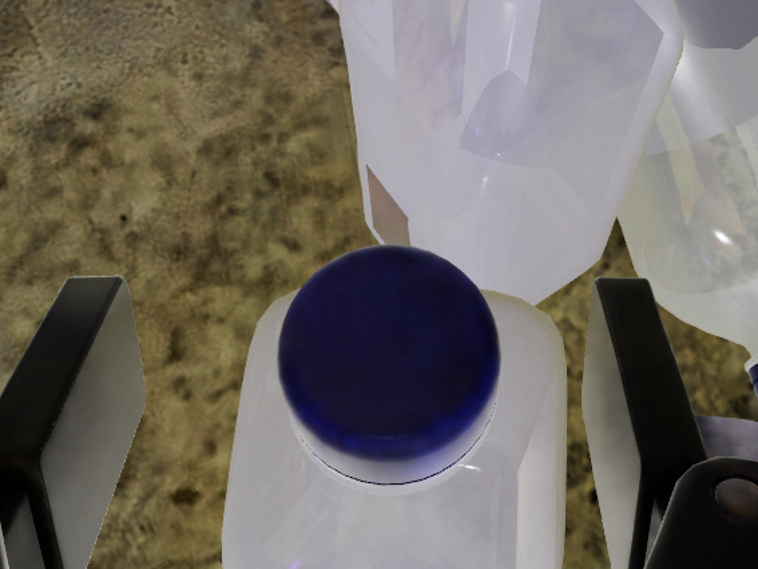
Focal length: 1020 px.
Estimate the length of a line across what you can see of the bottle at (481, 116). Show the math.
True span ≈ 7.3 cm
Opposite edges: (354, 116), (656, 116)
Span in pixels = 656 − 354 = 302 px
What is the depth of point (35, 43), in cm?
36.8
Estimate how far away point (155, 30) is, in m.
0.370
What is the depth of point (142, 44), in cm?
36.8
